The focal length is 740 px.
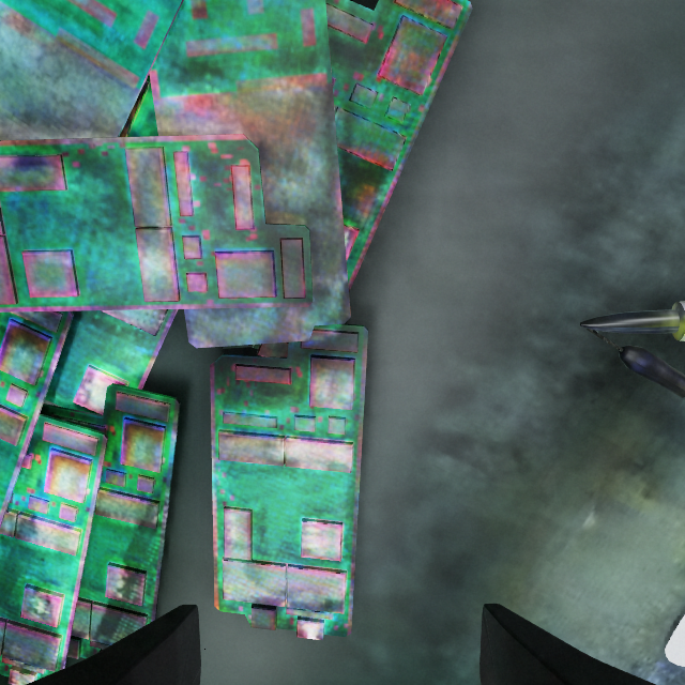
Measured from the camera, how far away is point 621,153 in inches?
6.54

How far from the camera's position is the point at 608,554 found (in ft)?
0.63

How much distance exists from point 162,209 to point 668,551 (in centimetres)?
15.2

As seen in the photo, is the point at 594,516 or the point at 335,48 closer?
the point at 335,48

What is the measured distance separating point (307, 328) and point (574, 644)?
0.377 feet

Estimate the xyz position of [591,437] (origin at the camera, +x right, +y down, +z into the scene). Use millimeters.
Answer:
(62, 24, 185)

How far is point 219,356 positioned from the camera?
0.18 meters

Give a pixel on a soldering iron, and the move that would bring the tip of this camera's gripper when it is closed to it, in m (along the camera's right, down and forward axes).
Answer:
(648, 362), offset (0.065, -0.047, 0.030)

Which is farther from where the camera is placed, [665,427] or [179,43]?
[665,427]

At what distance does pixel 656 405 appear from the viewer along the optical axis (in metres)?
0.18

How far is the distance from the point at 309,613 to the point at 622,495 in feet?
0.29

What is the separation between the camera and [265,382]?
0.607 ft

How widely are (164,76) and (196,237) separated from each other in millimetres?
35

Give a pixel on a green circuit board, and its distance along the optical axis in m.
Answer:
[280,524], 0.198 m

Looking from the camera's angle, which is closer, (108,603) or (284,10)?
(284,10)

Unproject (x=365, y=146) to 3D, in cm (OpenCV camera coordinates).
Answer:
(0.5, -4.5, 16.8)

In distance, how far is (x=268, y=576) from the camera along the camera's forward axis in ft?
0.66

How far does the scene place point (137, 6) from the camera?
0.502ft

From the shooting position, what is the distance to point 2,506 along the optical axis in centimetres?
19.4
